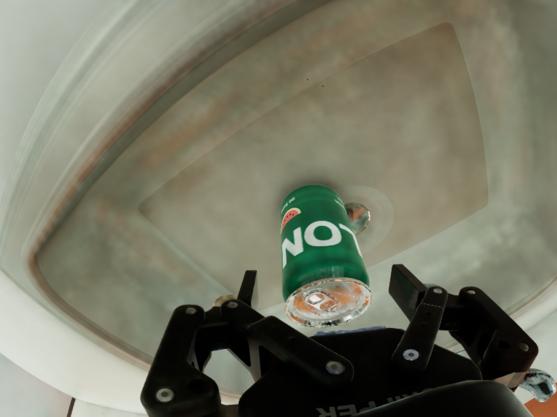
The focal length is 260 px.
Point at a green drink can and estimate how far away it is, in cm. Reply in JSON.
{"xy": [325, 260], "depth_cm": 14.3}
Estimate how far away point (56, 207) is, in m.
0.092
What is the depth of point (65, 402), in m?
0.700
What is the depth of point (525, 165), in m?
0.175
